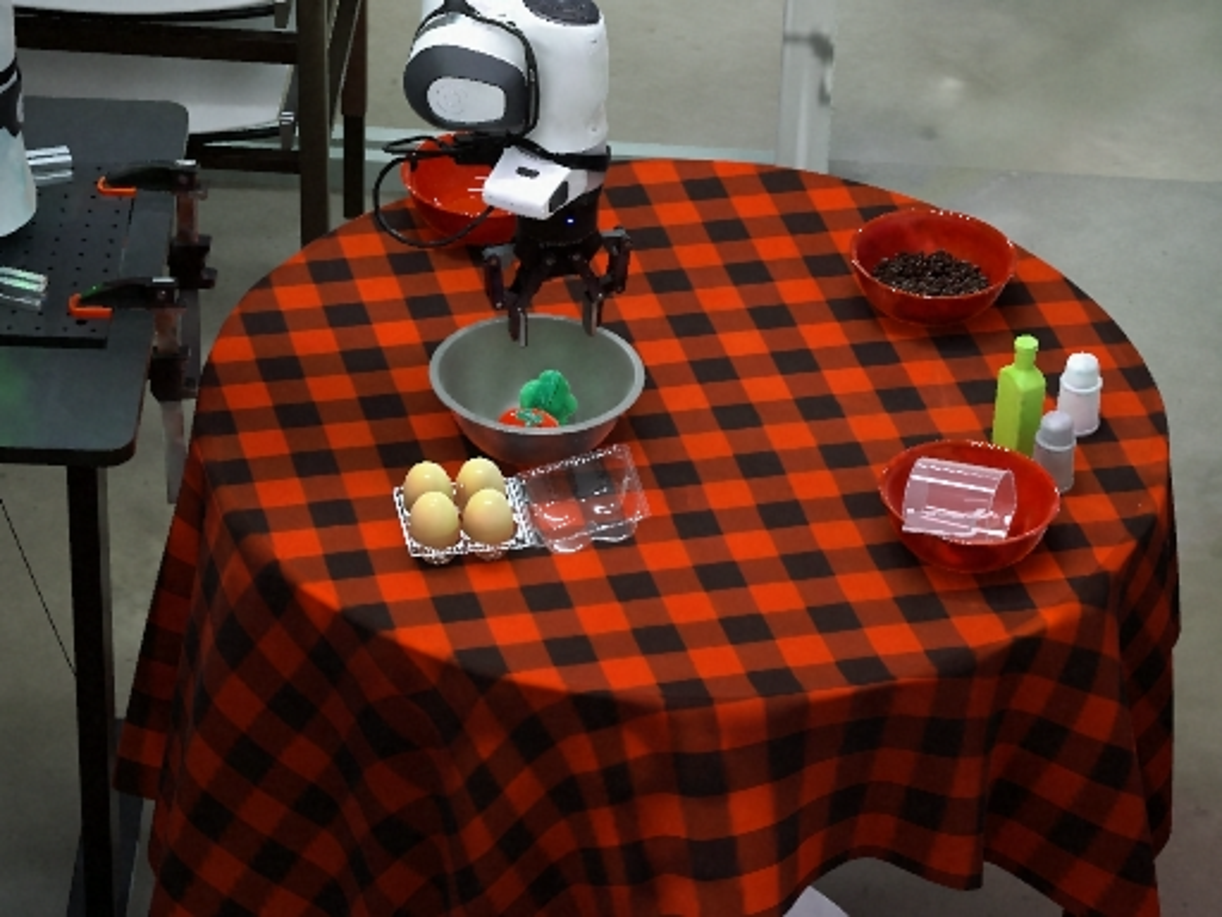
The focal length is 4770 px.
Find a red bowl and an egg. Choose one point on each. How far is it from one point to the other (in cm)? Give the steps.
Red bowl: at (941, 550), depth ~ 422.8 cm
Egg: at (490, 528), depth ~ 422.6 cm
Gap in the image plane ~ 40.0 cm
Depth gap = 422.8 - 422.6 = 0.2 cm
Total distance = sqrt(gap in the image plane**2 + depth gap**2) = sqrt(40.0**2 + 0.2**2) = 40.0 cm
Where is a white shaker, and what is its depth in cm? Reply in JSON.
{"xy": [1079, 390], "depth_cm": 443.0}
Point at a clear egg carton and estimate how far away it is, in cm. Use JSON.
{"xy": [583, 483], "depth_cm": 432.0}
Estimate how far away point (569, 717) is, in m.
4.13
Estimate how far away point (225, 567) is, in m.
4.31
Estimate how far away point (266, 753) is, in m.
4.34
